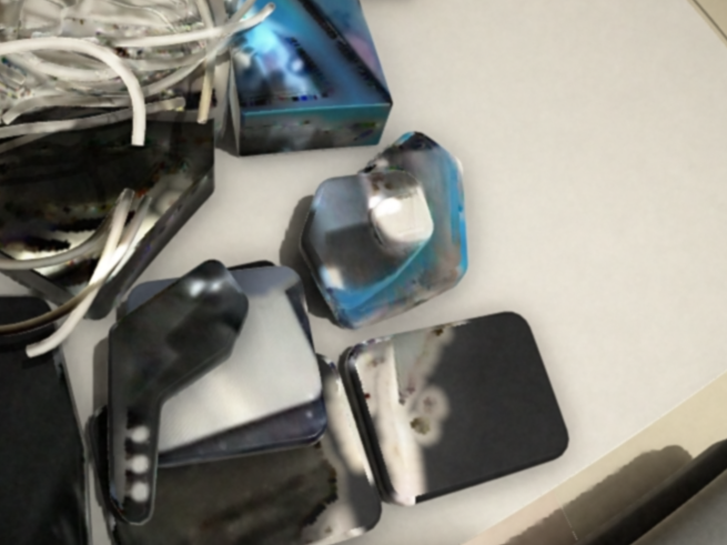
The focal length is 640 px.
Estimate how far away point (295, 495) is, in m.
0.21
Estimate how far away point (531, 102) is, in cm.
30.5
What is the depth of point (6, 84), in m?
0.19
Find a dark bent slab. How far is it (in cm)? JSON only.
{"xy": [169, 339], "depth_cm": 19.3}
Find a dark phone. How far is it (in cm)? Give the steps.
Position in the image: (497, 420)
Endpoints: (433, 326), (481, 483)
Apparent span = √((481 - 433)² + (483 - 326)²) = 164 px
Physical span ≈ 6.1 cm
Distance = focal length × physical span / apparent span = 640 × 6.1 / 164 = 23.8 cm
